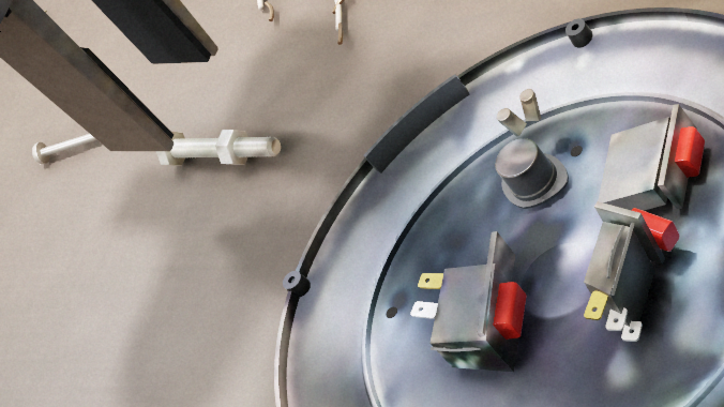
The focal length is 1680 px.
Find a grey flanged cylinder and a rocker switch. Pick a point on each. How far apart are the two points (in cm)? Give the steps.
Grey flanged cylinder: pixel (526, 181), depth ≈ 53.3 cm
Rocker switch: pixel (676, 145), depth ≈ 50.9 cm
Gap in the image plane ≈ 4.5 cm
Depth gap = 53.3 − 50.9 = 2.4 cm
Total distance = √(gap in the image plane² + depth gap²) = √(4.5² + 2.4²) = 5.1 cm
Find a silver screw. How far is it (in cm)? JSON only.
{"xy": [41, 154], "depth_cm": 69.4}
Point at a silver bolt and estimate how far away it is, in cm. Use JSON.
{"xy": [238, 148], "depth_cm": 62.6}
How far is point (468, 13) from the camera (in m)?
0.614
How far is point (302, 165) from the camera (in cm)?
61.7
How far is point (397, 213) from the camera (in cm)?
56.9
